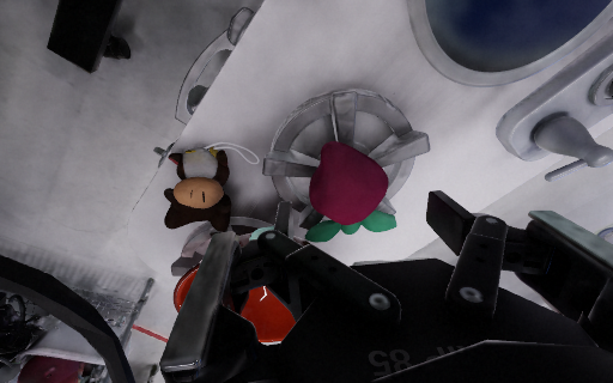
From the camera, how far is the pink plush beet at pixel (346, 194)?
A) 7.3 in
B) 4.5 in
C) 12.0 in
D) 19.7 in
A
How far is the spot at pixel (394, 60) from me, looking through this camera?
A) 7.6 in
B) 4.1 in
A
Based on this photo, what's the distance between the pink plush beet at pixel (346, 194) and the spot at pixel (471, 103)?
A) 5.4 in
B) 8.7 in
A
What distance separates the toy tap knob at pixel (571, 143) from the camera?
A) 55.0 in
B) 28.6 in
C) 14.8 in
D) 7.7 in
D
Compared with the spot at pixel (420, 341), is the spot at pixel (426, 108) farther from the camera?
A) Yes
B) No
A
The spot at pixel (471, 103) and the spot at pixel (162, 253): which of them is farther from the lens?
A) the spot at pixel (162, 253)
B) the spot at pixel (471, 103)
A
